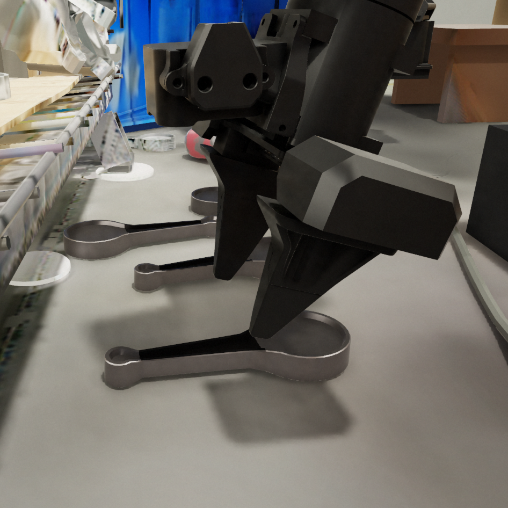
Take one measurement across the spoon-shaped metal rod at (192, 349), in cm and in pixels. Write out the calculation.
True size ≈ 13.7 cm
Opposite edges: (105, 352), (350, 344)
Size in the image = √((350 − 105)² + (352 − 344)²) = 245 px
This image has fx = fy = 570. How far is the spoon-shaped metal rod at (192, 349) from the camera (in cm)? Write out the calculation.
Distance = focal length × true size / size in the image = 570 × 13.7 / 245 = 31.9 cm
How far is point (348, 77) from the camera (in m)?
0.244
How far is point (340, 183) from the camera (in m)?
0.193
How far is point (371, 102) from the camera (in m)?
0.254
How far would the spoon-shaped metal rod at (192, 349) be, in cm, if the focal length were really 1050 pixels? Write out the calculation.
Distance = focal length × true size / size in the image = 1050 × 13.7 / 245 = 58.7 cm
